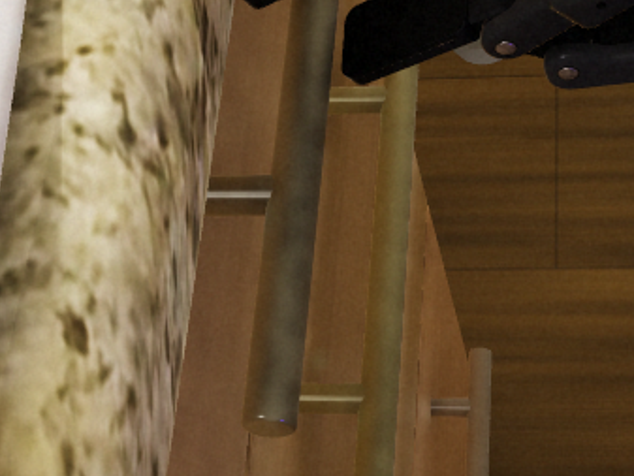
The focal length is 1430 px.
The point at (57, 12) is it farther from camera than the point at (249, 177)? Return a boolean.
false
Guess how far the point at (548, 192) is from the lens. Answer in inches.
46.8 inches
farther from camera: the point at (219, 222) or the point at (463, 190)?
the point at (463, 190)
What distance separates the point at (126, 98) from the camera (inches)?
10.1 inches
